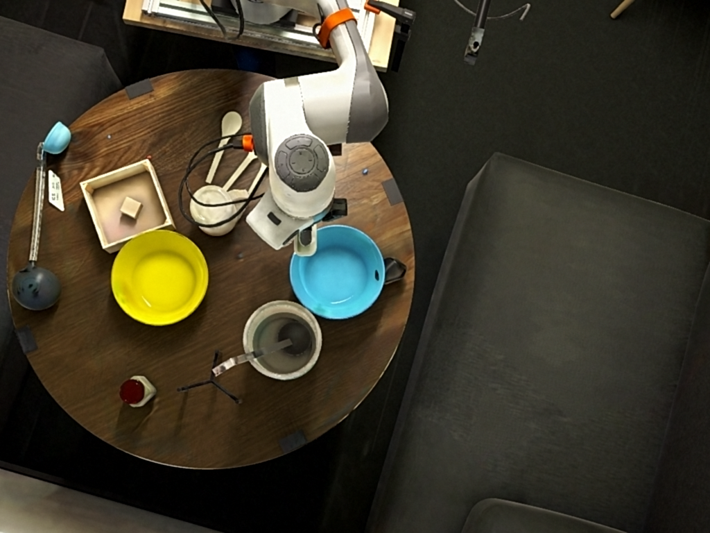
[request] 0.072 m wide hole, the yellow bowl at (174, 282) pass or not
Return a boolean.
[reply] false
